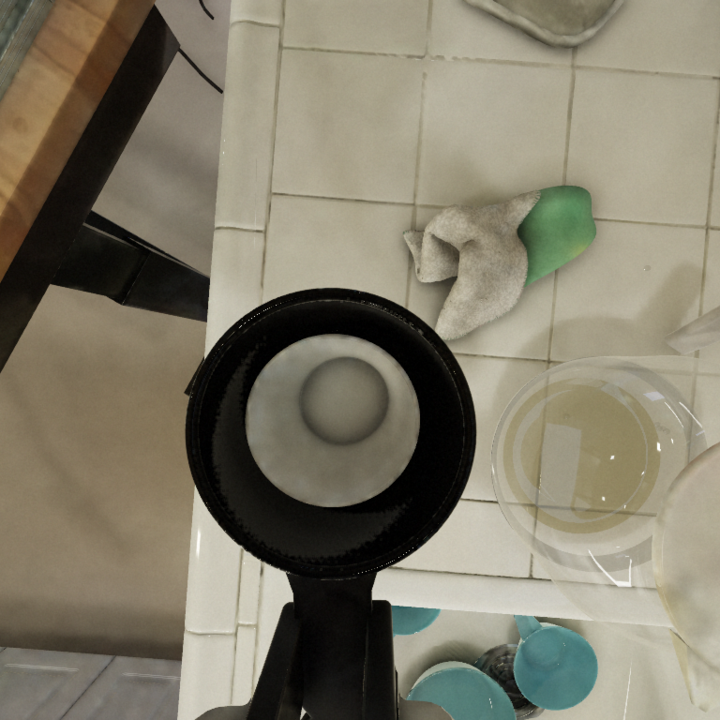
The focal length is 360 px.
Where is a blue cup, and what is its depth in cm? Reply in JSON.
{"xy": [564, 667], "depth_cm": 45.6}
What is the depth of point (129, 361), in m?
1.197
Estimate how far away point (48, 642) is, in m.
1.209
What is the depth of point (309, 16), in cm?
27.2
